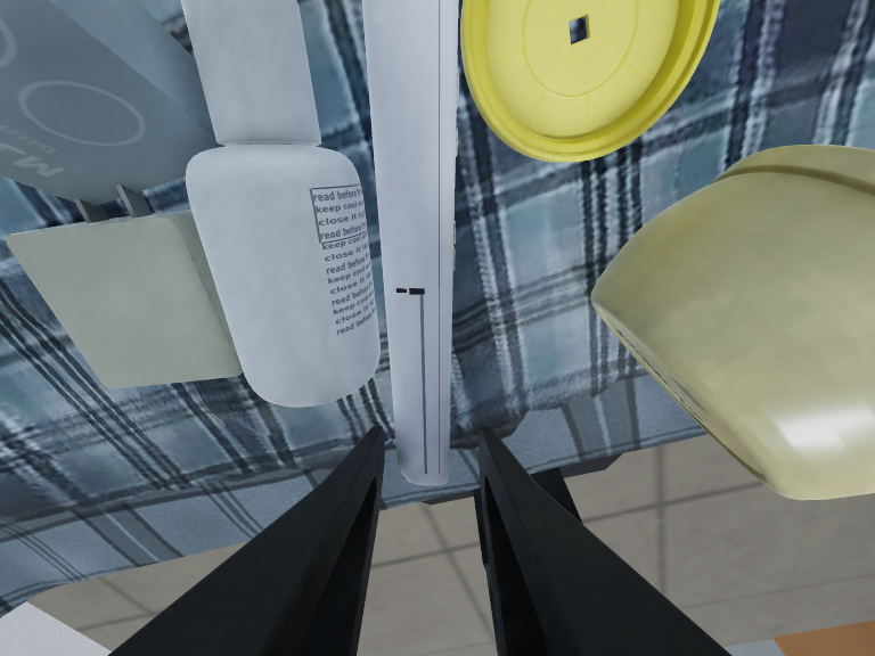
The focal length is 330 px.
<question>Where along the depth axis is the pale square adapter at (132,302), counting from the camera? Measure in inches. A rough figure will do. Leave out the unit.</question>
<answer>4</answer>
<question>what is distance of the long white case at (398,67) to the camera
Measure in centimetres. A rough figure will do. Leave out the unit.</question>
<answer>5</answer>
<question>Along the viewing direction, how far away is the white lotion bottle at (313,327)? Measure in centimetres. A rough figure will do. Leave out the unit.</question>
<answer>8</answer>
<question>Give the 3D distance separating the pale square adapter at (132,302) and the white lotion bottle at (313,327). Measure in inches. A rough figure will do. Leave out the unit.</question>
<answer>2</answer>
